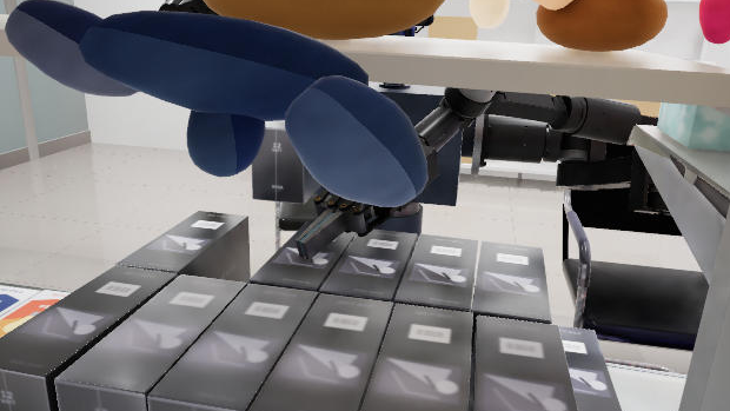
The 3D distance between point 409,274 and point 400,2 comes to 27.9 cm.
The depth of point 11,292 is 84.3 cm.
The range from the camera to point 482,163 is 119.8 cm.
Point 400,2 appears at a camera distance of 46.9 cm.
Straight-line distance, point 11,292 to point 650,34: 88.5 cm.
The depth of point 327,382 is 42.8 cm.
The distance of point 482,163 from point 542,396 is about 81.7 cm.
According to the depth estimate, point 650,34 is 51.8 cm from the camera.
